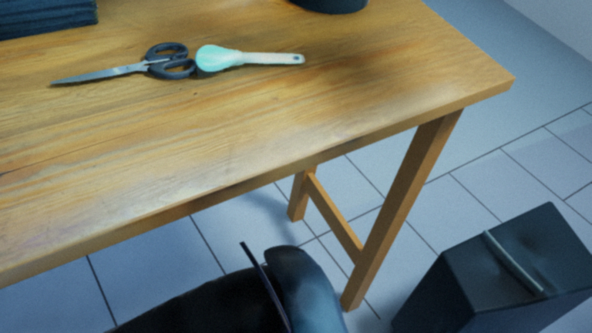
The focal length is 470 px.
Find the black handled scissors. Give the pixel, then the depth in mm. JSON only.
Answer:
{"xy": [179, 59], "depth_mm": 572}

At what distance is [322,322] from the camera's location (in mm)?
473

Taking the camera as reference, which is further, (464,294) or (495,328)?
(495,328)

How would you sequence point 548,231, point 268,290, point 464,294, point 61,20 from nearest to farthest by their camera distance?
point 268,290
point 61,20
point 464,294
point 548,231

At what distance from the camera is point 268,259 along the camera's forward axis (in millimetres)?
558

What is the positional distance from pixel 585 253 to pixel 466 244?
0.274 m

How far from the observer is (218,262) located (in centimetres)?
128.3

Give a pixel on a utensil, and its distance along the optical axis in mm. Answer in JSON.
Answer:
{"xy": [211, 58], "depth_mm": 564}

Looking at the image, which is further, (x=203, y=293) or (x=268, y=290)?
(x=203, y=293)

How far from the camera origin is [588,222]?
1.596m

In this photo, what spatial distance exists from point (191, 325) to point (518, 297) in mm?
657

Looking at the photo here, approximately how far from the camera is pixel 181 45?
0.593 m

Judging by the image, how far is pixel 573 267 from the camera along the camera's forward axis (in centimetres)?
99.0

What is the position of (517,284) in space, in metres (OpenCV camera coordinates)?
(0.446, 0.238, 0.938)

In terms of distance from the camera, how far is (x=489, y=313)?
89.3cm

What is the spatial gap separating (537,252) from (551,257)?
0.029 m

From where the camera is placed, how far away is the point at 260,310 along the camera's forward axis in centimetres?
58.8

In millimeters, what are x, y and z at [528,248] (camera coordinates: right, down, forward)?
(503, 178, 1010)

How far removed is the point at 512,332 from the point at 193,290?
2.615 ft
